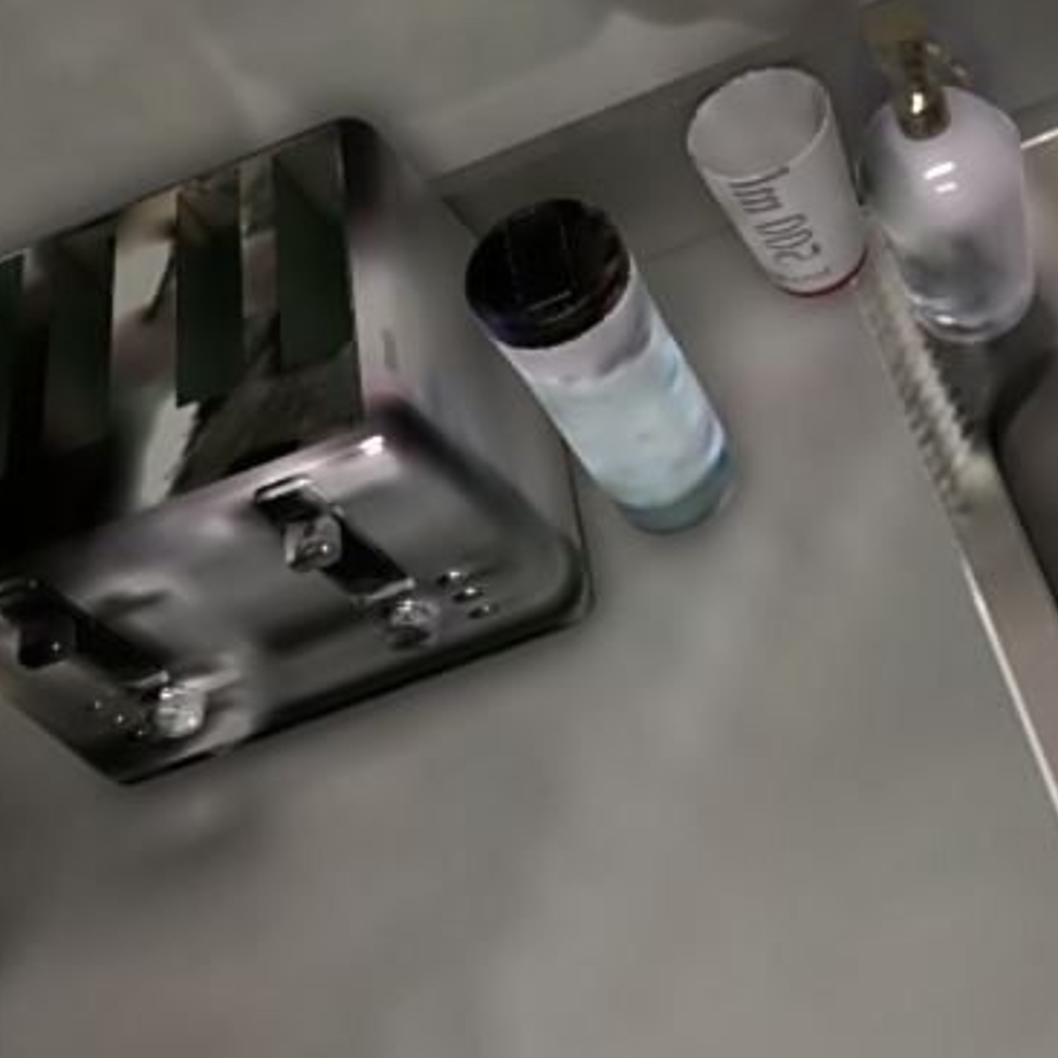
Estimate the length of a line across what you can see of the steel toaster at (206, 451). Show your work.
True size ≈ 27.1 cm
Opposite edges: (109, 208), (314, 722)
Size in pixels = √((314 − 109)² + (722 − 208)²) = 553 px
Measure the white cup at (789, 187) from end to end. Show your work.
True size ≈ 12.4 cm
Opposite edges: (735, 78), (840, 288)
Size in pixels = √((840 − 735)² + (288 − 78)²) = 235 px
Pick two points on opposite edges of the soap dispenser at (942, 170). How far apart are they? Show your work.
True size ≈ 7.6 cm
Opposite edges: (855, 178), (1022, 164)
Size in pixels = √((1022 − 855)² + (178 − 164)²) = 168 px
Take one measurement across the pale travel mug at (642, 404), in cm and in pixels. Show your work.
True size ≈ 6.6 cm
Opposite edges: (571, 447), (693, 374)
Size in pixels = √((693 − 571)² + (447 − 374)²) = 142 px
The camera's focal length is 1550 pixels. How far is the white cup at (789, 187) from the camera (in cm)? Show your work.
Depth = focal length × true size / size in pixels = 1550 × 12.4 / 235 = 81.8 cm
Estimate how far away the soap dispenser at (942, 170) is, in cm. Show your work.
Depth = focal length × true size / size in pixels = 1550 × 7.6 / 168 = 70.1 cm
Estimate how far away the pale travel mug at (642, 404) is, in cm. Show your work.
Depth = focal length × true size / size in pixels = 1550 × 6.6 / 142 = 72.0 cm
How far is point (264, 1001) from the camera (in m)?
0.703
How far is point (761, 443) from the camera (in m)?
0.796
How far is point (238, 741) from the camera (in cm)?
77.8
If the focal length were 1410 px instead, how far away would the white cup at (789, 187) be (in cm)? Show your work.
Depth = focal length × true size / size in pixels = 1410 × 12.4 / 235 = 74.4 cm
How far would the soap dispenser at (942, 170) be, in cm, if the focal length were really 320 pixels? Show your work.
Depth = focal length × true size / size in pixels = 320 × 7.6 / 168 = 14.5 cm
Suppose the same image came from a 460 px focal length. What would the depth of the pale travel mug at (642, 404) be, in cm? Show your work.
Depth = focal length × true size / size in pixels = 460 × 6.6 / 142 = 21.4 cm
